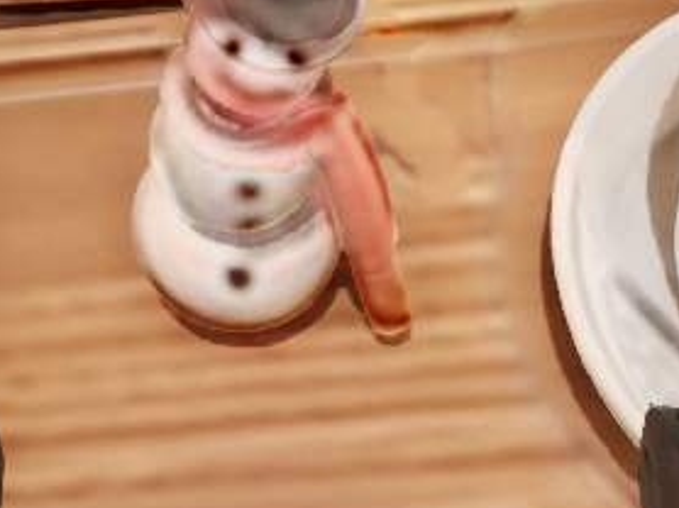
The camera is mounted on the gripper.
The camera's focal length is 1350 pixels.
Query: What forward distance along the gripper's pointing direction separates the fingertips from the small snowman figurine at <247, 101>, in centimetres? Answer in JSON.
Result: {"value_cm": 5.5}
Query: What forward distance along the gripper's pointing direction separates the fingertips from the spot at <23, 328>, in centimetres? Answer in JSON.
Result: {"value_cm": 7.4}
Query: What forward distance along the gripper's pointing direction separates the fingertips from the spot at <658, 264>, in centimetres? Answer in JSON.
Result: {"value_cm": 8.1}
